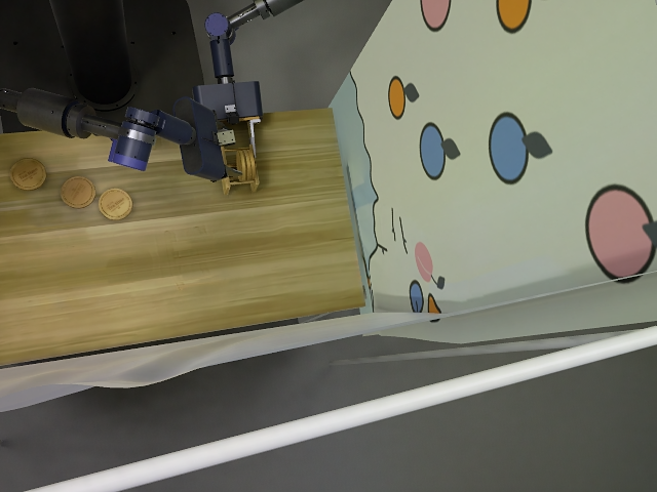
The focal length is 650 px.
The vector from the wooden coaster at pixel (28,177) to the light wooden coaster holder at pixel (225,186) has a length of 1.4 feet.
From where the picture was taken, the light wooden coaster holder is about 5.0 feet away.
